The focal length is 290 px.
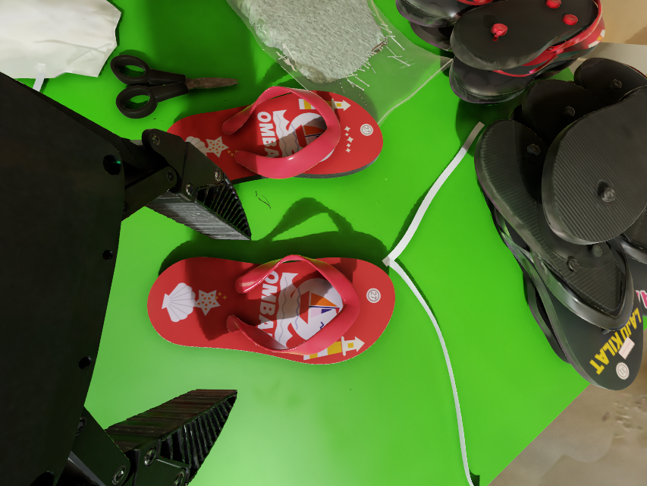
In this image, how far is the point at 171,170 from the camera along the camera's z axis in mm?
117

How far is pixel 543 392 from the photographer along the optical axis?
0.814 feet

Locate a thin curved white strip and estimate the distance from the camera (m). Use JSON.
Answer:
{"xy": [471, 137], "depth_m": 0.294}

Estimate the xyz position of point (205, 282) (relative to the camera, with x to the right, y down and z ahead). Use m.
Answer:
(-0.082, 0.028, 0.209)

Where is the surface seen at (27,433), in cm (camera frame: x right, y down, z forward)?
(-5.5, 3.6, 5.8)

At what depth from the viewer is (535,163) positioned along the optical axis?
0.238m

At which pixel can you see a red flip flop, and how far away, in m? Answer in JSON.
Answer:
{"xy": [306, 329], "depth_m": 0.209}

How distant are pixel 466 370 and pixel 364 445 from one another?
0.342 feet

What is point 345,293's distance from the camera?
7.68 inches

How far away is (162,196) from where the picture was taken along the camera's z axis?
12.5cm

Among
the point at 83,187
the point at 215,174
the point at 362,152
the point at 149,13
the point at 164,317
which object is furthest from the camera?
the point at 149,13

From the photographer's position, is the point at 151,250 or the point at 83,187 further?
the point at 151,250

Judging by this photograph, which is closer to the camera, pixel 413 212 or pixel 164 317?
pixel 164 317

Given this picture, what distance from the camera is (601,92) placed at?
0.888 ft

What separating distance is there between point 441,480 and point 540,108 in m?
0.329

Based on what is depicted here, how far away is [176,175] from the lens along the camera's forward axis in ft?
0.391

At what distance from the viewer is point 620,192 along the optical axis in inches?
7.73

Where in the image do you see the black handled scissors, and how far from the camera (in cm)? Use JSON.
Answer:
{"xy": [168, 89], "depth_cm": 24.5}

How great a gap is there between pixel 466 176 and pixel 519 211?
8.3cm

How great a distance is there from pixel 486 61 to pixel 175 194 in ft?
0.815
